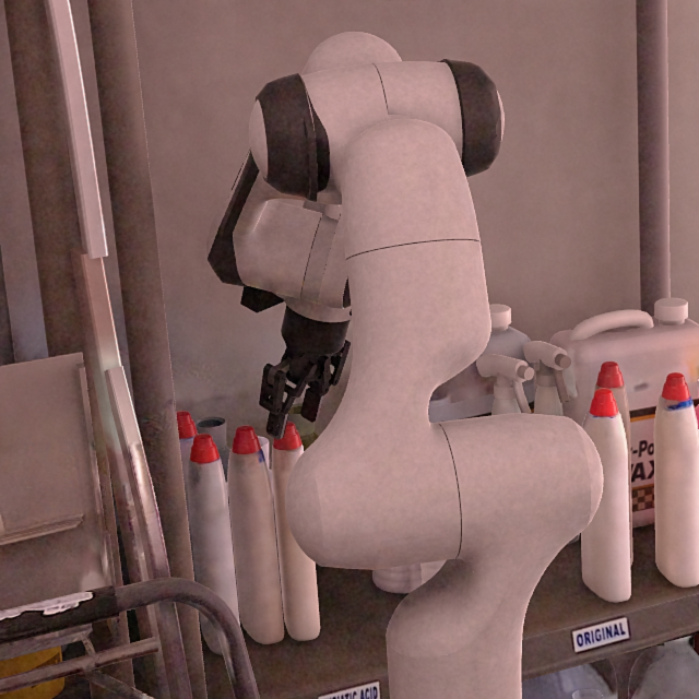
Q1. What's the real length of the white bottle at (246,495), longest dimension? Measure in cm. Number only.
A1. 24

